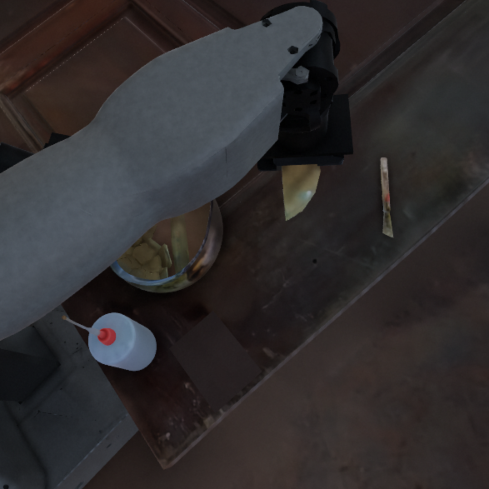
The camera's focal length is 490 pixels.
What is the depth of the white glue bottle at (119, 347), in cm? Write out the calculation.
True size ≈ 5.1 cm
Opposite edges: (111, 365), (133, 320)
Size in pixels = √((133 - 111)² + (365 - 320)²) = 50 px
Depth = focal length · true size / size in pixels = 490 · 5.1 / 50 = 50.0 cm
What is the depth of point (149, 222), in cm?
35.3
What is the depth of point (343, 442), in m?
1.133
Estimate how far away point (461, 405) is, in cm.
111.6
